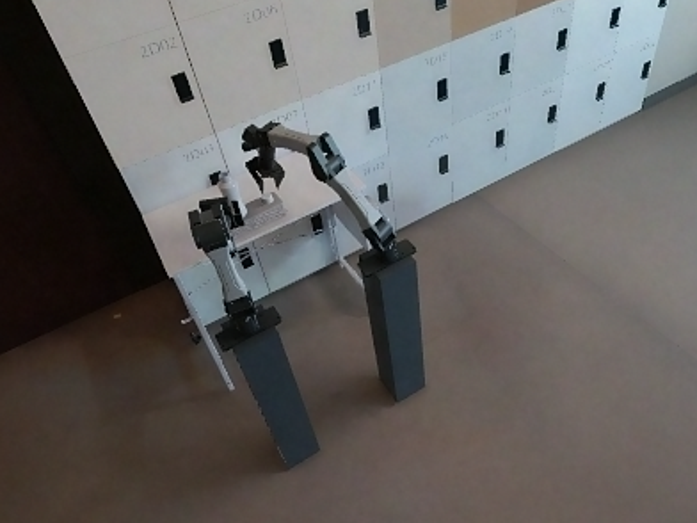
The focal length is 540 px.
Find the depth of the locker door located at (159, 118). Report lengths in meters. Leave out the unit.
1.97
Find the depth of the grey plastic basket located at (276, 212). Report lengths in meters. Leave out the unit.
2.00
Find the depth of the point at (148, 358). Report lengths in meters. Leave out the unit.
2.63
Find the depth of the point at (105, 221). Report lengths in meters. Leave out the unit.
2.61
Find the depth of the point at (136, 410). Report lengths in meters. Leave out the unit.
2.44
